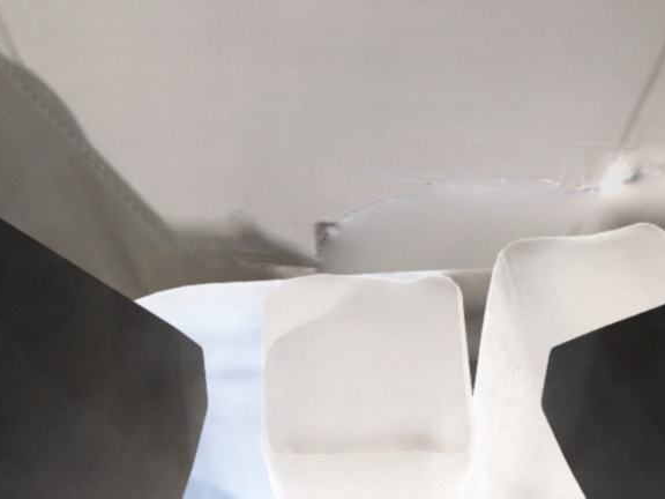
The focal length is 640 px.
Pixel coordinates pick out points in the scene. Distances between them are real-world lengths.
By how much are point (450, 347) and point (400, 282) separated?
0.058 ft

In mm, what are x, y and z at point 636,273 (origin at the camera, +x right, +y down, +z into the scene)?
(65, 5, 137)

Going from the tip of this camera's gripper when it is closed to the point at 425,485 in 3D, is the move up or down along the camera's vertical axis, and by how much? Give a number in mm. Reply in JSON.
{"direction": "down", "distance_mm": 25}

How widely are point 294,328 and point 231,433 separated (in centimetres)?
8.3

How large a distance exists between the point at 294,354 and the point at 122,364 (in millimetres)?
60

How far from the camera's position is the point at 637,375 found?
7.5 cm

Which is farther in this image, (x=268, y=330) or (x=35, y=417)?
(x=268, y=330)

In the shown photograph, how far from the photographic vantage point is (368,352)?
123 mm

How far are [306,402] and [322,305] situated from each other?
20 millimetres

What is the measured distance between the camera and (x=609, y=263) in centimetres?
13.9

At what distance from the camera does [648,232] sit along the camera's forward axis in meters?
0.14

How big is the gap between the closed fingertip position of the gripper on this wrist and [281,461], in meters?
0.03

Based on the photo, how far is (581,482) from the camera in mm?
90

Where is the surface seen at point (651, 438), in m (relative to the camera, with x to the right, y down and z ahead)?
(0.036, 0.021, 0.072)

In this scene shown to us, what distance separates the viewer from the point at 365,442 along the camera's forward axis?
115mm

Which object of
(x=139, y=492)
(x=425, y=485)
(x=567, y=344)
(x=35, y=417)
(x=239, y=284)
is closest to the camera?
(x=35, y=417)

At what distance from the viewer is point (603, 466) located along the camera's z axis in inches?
3.29

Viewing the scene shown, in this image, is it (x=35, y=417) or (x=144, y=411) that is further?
(x=144, y=411)

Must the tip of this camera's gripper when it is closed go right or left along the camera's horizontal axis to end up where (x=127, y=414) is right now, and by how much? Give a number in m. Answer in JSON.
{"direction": "left", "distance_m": 0.028}

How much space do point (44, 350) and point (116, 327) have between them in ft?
0.05

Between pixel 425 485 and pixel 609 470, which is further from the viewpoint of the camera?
pixel 425 485

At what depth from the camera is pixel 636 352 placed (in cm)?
7.5

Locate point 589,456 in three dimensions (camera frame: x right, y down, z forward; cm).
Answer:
(3.5, 2.8, 8.7)

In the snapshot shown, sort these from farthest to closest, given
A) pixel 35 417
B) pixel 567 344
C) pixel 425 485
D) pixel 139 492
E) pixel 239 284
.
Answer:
pixel 239 284 → pixel 425 485 → pixel 567 344 → pixel 139 492 → pixel 35 417

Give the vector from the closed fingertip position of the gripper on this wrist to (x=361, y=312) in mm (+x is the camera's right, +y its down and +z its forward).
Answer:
(-1, -8, 24)

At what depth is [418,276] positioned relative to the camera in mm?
184

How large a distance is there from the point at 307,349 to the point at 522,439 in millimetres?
53
